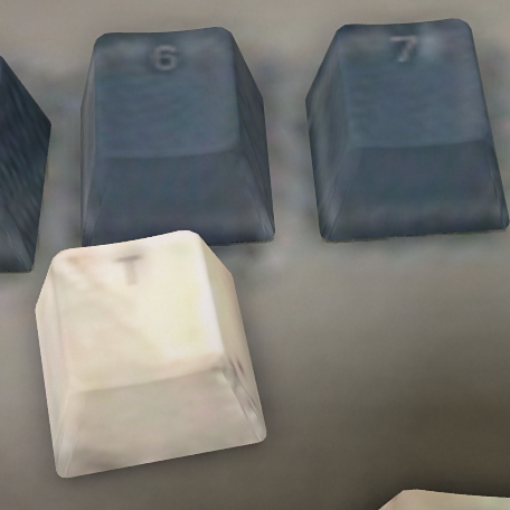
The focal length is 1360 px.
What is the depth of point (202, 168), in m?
0.123
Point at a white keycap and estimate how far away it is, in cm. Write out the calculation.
Position in the image: (156, 392)
Endpoints: (122, 242), (163, 460)
Size in pixels = √((163 − 122)² + (460 − 242)²) = 222 px
True size ≈ 1.9 cm
Distance = focal length × true size ÷ size in pixels = 1360 × 1.9 ÷ 222 = 11.6 cm
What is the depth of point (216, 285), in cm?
11.8
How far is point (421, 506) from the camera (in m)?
0.101
